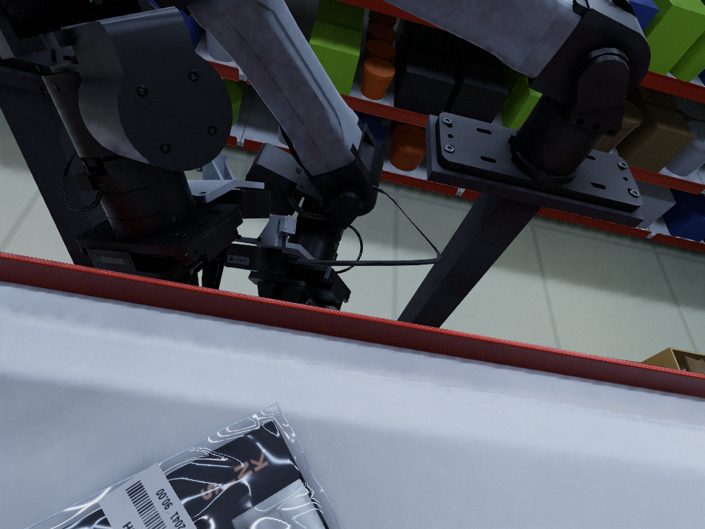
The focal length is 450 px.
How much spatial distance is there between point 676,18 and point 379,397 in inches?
61.10

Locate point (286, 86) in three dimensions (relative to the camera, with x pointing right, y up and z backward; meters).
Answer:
(-0.056, 0.151, -0.386)

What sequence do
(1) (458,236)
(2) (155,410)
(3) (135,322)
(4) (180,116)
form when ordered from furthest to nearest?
(1) (458,236) → (3) (135,322) → (2) (155,410) → (4) (180,116)

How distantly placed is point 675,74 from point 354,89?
3.370ft

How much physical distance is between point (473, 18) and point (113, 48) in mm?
236

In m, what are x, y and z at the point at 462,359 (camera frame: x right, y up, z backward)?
(0.075, -0.065, -0.310)

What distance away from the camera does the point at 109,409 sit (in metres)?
0.24

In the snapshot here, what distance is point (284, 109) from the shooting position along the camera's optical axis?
0.40 m

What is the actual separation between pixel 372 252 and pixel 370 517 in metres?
1.41

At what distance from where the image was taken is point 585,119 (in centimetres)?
34.4

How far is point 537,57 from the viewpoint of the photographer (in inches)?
12.64

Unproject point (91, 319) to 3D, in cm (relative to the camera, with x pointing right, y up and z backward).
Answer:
(-15.4, -3.3, -26.7)

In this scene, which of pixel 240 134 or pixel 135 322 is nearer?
pixel 135 322

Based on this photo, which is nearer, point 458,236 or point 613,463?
point 613,463

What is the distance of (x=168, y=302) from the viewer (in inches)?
10.96

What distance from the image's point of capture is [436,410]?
285mm

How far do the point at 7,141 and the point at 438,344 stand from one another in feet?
5.95

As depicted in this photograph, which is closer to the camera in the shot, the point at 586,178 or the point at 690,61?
the point at 586,178

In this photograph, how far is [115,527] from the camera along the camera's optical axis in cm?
19.6

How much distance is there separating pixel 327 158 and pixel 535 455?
11.72 inches

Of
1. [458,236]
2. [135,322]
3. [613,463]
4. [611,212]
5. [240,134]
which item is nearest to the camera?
[135,322]

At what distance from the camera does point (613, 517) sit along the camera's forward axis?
0.27 metres

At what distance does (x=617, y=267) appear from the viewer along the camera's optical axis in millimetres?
1898
